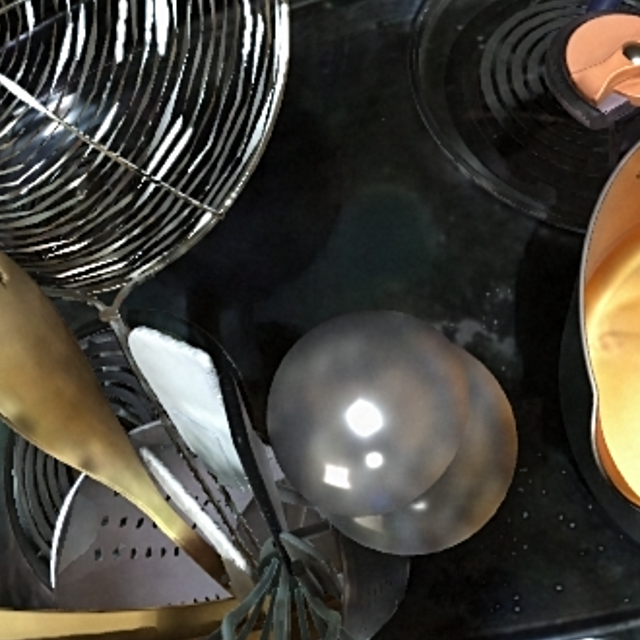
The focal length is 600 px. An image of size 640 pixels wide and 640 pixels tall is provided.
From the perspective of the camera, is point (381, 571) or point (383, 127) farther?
point (383, 127)

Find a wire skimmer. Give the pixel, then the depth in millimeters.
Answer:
[189,241], 172 millimeters

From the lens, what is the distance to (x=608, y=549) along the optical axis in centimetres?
30.6

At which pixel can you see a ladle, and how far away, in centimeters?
[348, 394], 14.5 centimeters

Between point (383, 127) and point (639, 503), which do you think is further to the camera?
point (383, 127)

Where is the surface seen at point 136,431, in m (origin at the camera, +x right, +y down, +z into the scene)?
(-0.069, 0.041, 0.215)

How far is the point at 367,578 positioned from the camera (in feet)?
0.691

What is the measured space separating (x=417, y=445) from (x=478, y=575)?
0.227 meters

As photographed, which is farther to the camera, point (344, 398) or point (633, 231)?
point (633, 231)

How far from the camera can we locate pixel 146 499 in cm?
22.2

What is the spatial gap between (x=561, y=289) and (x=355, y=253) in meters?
0.142

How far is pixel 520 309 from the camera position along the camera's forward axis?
0.368m

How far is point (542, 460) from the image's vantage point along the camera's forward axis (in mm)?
335

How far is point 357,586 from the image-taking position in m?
0.194

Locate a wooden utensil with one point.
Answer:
[4,350]

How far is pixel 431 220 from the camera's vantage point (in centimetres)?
40.7

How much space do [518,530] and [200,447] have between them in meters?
0.222

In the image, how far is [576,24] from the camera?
0.798 ft

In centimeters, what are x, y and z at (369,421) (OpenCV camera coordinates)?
(1.2, 2.5, 14.3)

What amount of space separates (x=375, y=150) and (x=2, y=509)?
0.425 m
